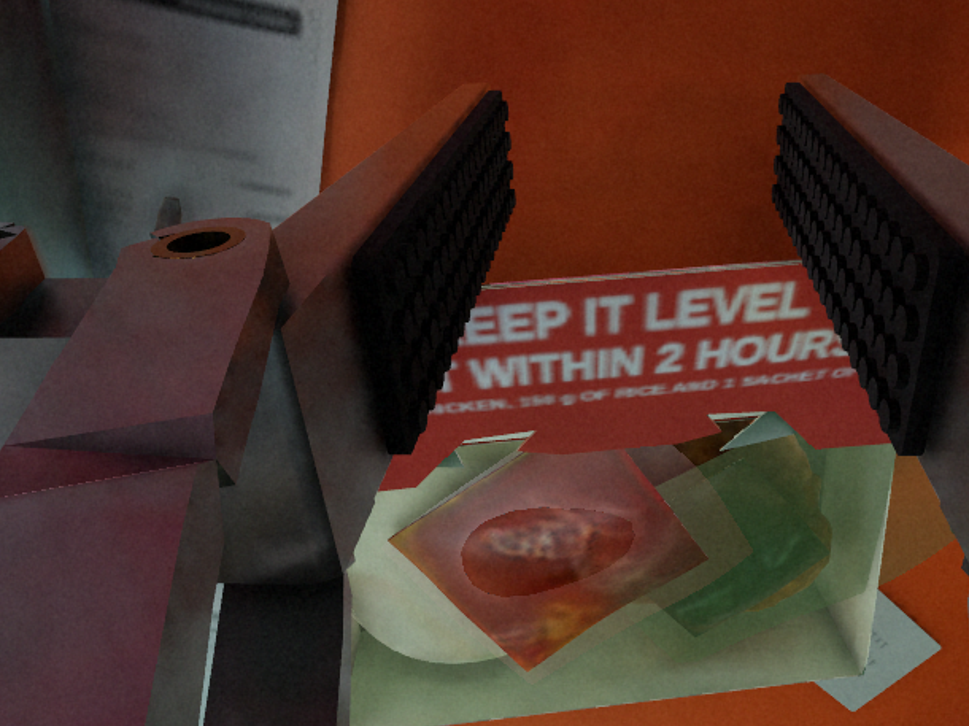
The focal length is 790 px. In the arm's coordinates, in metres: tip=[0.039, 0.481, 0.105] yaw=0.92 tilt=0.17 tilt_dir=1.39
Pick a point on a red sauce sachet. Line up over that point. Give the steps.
Red sauce sachet: at (574, 547)
Going straight down, the gripper lands at: (581, 84)
Offset right in the image: about -0.012 m
Offset up in the image: about -0.126 m
Image right, in the arm's axes = (cos(yaw), sin(yaw)) = (cos(0.92), sin(0.92)) = (0.606, 0.796)
Image up, in the arm's axes = (-sin(yaw), cos(yaw)) = (-0.796, 0.606)
Move = offset right * image right + offset up * image up = -0.012 * (0.606, 0.796) + (-0.126) * (-0.796, 0.606) = (0.093, -0.086) m
Goal = tip + move = (0.039, 0.481) + (0.093, -0.086) = (0.132, 0.395) m
Length of the move = sqrt(0.093^2 + (-0.086)^2) = 0.127 m
Lined up before the move (within 0.02 m)? 0.127 >= 0.02, so no
